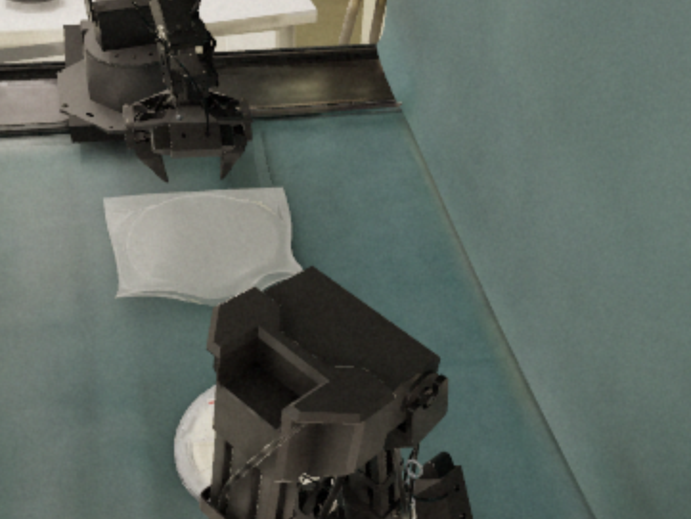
Quick one: depth of the plastic bag located at (215,265) (cm)? Tell me briefly. Roughly 113.5 cm from the viewpoint.
Point (177,426) or point (410,133), farther from camera? Answer in a sentence. The farther one is point (410,133).
Depth check: which is nearer the camera, point (222,27) or point (496,307)? Answer in a sentence. It's point (496,307).
How far back from point (345,489) is point (146,52) along the optical axis (cm)? Tell me briefly. Something like 69.2 cm.
Find the distance between point (613,255) and the camera. In cm, please. Answer in a sentence. It's about 84.4 cm away.
